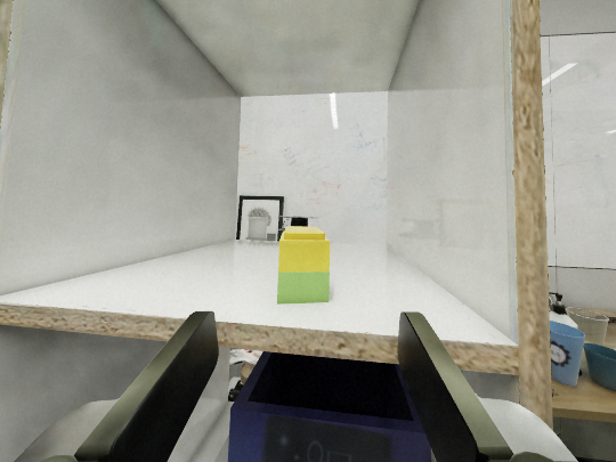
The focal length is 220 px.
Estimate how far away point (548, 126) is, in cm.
112.1
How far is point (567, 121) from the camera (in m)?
1.113
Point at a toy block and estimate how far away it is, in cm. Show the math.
Pixel: (305, 250)
Opposite edges: (279, 249), (329, 249)
Span in the image = 329 − 279 = 50 px
True span ≈ 3.1 cm
Distance from the camera = focal length × true span / span in the image = 220 × 3.1 / 50 = 13.6 cm
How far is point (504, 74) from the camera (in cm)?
10.4
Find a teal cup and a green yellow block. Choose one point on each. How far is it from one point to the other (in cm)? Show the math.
Teal cup: pixel (614, 365), depth ≈ 54.3 cm
Green yellow block: pixel (286, 289), depth ≈ 13.1 cm
Gap in the image plane ≈ 84.3 cm
Depth gap = 54.3 − 13.1 = 41.2 cm
Distance = √(gap in the image plane² + depth gap²) = √(84.3² + 41.2²) = 93.8 cm
